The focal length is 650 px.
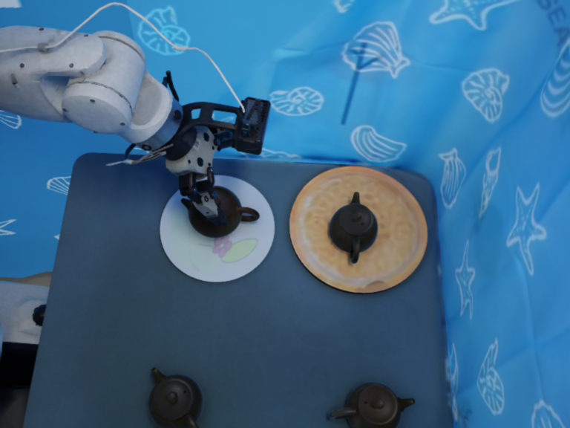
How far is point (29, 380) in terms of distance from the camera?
58.66 inches

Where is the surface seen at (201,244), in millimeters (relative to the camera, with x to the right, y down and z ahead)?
(-131, 48, 1025)

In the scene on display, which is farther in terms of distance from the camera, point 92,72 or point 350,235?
point 350,235

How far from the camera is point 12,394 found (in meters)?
1.346

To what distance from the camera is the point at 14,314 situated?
1.325 meters

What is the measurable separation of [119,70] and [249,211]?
13.50 inches

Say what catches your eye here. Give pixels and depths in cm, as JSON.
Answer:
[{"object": "brown teapot", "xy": [194, 218], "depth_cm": 99.8}]

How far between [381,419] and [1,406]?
848mm

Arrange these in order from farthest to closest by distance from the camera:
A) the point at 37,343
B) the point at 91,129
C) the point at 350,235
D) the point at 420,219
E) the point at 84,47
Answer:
the point at 37,343
the point at 420,219
the point at 350,235
the point at 91,129
the point at 84,47

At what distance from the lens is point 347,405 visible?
906mm

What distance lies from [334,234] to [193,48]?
376 mm

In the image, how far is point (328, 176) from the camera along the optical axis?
3.573ft

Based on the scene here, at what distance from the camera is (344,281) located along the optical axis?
1.010m

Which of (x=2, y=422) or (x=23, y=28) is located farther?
(x=2, y=422)

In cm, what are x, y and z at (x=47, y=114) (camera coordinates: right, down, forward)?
(-28.2, -11.8, 77.8)

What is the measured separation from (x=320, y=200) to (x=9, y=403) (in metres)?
0.790

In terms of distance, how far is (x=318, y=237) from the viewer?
104.6 cm

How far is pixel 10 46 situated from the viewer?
73.6 cm
